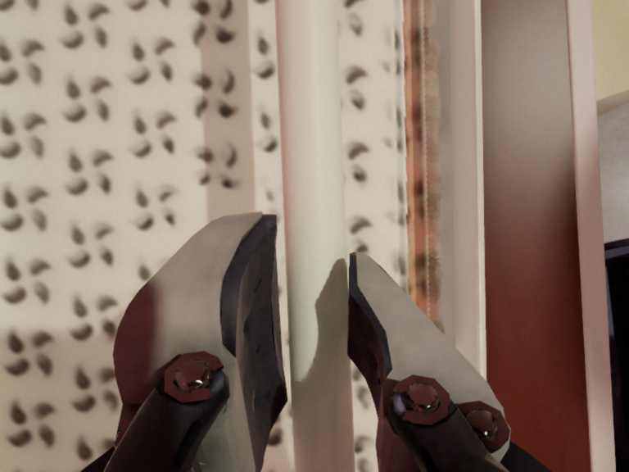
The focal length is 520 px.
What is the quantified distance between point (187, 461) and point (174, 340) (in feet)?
0.06

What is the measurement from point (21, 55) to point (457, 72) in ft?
0.51

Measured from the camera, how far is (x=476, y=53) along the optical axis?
0.16 meters

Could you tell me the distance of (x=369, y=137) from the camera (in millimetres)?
187

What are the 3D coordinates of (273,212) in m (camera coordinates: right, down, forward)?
(-0.015, -0.009, 0.188)

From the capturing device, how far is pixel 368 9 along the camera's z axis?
0.18 meters

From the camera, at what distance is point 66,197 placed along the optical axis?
7.49 inches

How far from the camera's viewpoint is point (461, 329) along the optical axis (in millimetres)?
180

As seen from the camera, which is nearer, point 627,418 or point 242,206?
point 242,206

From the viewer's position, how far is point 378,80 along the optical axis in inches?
7.32

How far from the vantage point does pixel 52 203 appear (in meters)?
0.19

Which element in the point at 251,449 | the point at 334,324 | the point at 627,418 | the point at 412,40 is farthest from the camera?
the point at 627,418

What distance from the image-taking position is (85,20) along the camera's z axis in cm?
18.8

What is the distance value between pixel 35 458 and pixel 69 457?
0.01 meters

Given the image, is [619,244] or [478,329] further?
[619,244]

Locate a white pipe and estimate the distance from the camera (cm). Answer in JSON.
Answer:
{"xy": [320, 203], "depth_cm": 12.2}

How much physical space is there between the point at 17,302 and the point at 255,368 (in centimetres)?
12.7

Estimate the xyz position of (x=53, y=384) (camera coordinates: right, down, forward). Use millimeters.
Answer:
(-97, 55, 192)
